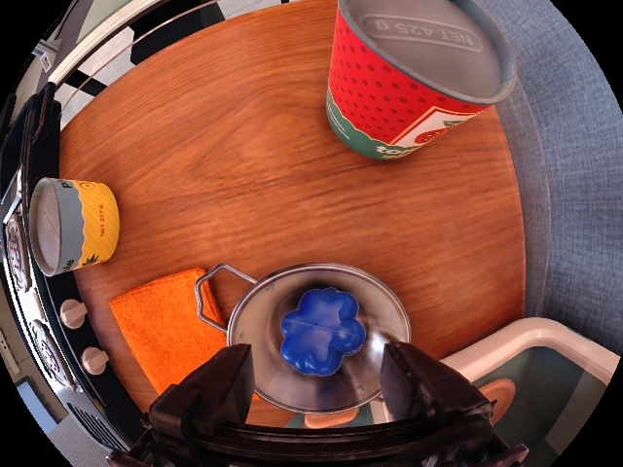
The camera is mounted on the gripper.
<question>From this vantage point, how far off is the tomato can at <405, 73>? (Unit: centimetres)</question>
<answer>About 4.4 cm.</answer>
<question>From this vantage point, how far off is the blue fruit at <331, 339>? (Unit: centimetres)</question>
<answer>About 9.6 cm.</answer>
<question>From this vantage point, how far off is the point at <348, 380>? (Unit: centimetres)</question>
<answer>About 12.4 cm.</answer>
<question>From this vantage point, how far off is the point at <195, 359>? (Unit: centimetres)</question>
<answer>About 13.0 cm.</answer>
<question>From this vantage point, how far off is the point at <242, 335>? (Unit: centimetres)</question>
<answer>About 11.1 cm.</answer>
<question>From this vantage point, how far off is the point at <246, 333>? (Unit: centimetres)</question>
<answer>About 11.6 cm.</answer>
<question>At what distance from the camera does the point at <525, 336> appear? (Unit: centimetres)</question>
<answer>About 11.0 cm.</answer>
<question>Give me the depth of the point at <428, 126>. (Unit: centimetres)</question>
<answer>About 6.7 cm.</answer>
